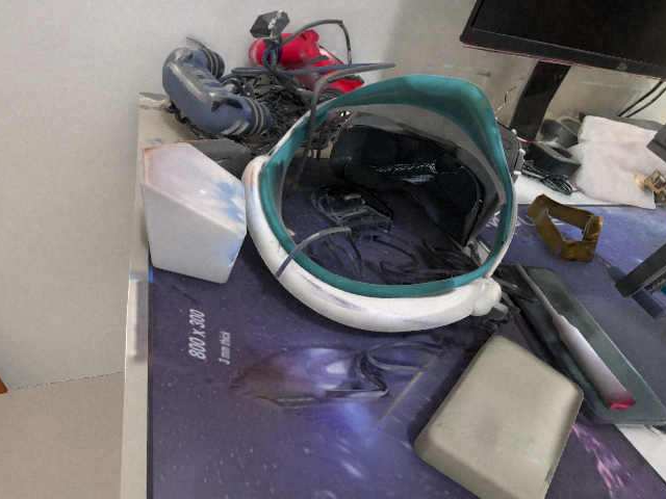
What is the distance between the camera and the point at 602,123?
70.0 centimetres

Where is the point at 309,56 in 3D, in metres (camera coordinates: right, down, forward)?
(-0.036, -0.280, 0.526)

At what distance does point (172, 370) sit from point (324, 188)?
25.9 cm

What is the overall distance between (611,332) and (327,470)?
31.3 cm

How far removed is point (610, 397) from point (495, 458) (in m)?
0.13

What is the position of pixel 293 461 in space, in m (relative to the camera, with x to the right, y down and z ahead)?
(-0.022, 0.118, 0.202)

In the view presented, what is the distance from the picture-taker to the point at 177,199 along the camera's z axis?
23.0 cm

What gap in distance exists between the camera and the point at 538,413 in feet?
0.79

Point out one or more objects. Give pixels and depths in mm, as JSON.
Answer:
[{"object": "white container", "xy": [210, 219], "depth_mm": 237}, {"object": "blue game controller", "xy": [210, 102], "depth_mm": 375}, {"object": "beige-grey block", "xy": [488, 411], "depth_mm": 232}, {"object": "long silver cylinder", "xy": [612, 396], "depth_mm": 273}]

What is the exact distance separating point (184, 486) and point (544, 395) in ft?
0.75

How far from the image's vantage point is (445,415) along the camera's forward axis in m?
0.22

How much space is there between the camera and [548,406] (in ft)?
0.81

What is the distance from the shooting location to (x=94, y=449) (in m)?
0.80

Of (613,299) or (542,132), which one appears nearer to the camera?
(613,299)

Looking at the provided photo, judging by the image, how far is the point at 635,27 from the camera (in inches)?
20.57

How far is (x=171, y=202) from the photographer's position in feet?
0.76

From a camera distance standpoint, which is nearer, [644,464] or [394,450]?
[394,450]
